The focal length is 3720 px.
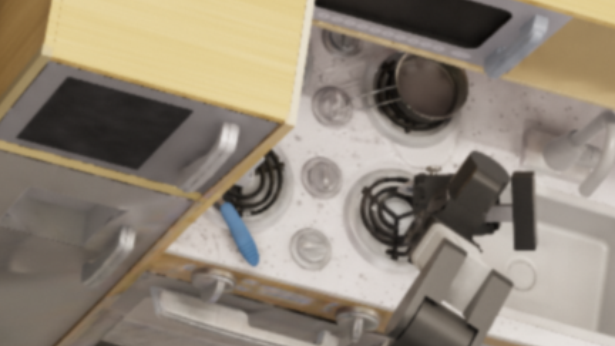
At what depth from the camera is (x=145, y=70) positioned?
401.2 cm

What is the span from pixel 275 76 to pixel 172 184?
0.27 meters

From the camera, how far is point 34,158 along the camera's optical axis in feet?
13.97

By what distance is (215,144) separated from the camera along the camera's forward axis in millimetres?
4086

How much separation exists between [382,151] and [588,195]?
26.3cm

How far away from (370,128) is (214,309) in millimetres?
296

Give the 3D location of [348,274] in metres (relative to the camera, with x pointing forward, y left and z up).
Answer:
(4.525, -0.049, -0.123)

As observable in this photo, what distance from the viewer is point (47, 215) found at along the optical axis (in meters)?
4.49

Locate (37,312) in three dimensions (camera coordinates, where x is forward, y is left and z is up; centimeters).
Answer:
(472.3, 34.3, -17.7)

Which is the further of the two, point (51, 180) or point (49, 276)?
point (49, 276)

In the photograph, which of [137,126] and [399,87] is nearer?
[137,126]

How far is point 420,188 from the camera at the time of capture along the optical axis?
4.40 metres

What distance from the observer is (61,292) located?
464.5cm

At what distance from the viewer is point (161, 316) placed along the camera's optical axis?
180.04 inches

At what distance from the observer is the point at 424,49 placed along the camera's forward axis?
4.38m

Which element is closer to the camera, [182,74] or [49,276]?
[182,74]

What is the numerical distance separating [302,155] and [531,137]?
1.005ft
